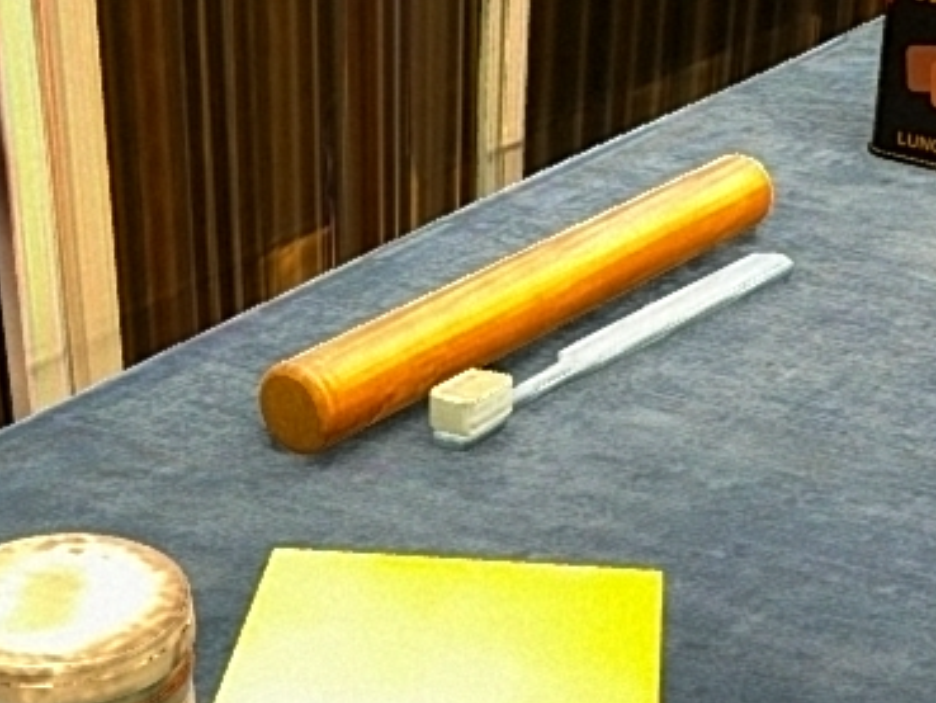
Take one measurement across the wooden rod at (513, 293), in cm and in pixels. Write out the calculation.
Actual size ≈ 2.6 cm
Opposite edges: (497, 261), (535, 337)
Size in the image = √((535 − 497)² + (337 − 261)²) = 85 px
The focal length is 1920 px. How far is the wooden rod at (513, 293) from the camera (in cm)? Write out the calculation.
Depth = focal length × actual size ÷ size in the image = 1920 × 2.6 ÷ 85 = 58.7 cm
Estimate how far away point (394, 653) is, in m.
0.314
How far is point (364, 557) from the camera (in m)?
0.341
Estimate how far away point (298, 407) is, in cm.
52.4
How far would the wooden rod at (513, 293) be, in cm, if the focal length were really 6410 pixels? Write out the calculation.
Depth = focal length × actual size ÷ size in the image = 6410 × 2.6 ÷ 85 = 196.1 cm
